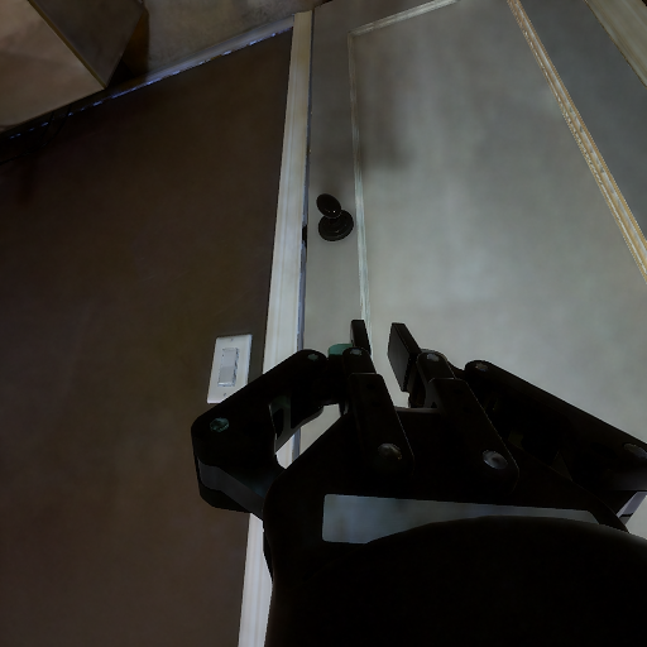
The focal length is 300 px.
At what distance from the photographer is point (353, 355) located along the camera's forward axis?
0.402ft

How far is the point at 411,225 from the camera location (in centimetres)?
54.3

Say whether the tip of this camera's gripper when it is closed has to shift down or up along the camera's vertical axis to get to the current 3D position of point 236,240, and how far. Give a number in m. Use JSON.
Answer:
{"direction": "up", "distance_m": 0.185}

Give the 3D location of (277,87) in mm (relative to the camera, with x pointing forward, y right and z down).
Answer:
(838, -128, -656)

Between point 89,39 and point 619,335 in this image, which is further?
point 89,39

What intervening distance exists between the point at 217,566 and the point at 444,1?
51.10 inches

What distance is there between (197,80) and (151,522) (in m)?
1.241

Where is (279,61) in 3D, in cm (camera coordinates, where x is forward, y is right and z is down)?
(89.2, -12.9, -77.6)

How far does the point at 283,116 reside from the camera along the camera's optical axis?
2.544 feet

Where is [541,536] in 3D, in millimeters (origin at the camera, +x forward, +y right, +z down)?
(36, 26, 26)

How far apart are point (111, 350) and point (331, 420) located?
0.496 m

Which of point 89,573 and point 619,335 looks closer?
point 619,335

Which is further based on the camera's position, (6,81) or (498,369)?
(6,81)

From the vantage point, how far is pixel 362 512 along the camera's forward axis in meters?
0.064

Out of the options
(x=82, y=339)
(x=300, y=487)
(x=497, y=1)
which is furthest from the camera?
(x=497, y=1)

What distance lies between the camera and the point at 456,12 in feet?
2.478

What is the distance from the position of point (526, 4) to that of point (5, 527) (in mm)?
1483

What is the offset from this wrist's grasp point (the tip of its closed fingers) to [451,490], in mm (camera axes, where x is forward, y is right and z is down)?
(-101, 0, 32)

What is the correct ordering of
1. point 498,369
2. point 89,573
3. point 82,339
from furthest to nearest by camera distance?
point 82,339, point 89,573, point 498,369

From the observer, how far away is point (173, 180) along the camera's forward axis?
80.6cm

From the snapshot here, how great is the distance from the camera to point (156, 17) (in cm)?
97.1

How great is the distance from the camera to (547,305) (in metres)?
0.427

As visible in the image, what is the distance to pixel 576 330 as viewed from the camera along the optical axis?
15.93 inches

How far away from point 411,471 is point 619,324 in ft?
1.612

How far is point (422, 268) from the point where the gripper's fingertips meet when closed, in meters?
0.371

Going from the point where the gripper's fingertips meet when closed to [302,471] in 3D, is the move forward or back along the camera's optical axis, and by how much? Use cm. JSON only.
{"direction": "back", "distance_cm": 9.8}

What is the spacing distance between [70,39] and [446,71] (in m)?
0.859
